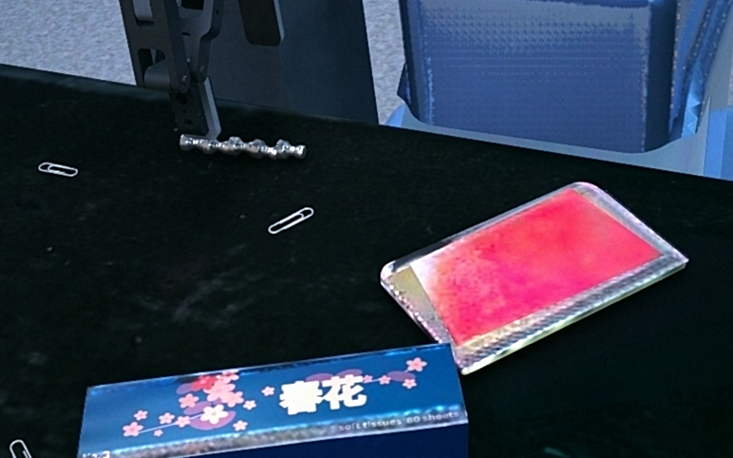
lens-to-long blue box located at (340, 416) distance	476mm.
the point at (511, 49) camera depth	844mm.
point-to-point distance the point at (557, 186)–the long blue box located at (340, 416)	214mm.
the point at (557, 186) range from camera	627mm.
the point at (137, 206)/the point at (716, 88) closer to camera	The point at (137, 206).
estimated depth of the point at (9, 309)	603mm.
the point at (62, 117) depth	737mm.
